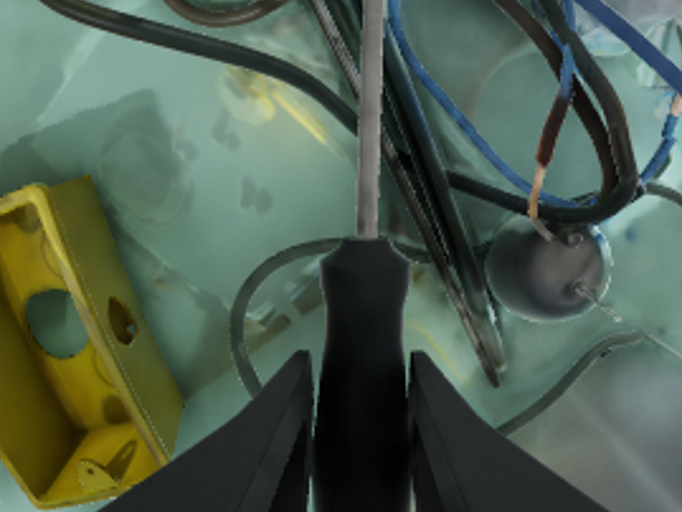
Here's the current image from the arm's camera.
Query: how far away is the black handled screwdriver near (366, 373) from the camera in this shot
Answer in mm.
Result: 101 mm
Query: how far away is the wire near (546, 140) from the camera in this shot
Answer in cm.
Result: 13.4 cm
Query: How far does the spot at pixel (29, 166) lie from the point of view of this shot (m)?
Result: 0.174 m
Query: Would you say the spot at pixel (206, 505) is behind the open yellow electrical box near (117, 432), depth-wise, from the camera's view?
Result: no
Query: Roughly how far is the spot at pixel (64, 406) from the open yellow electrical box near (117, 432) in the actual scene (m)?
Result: 0.027 m
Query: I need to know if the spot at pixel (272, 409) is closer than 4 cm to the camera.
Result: no
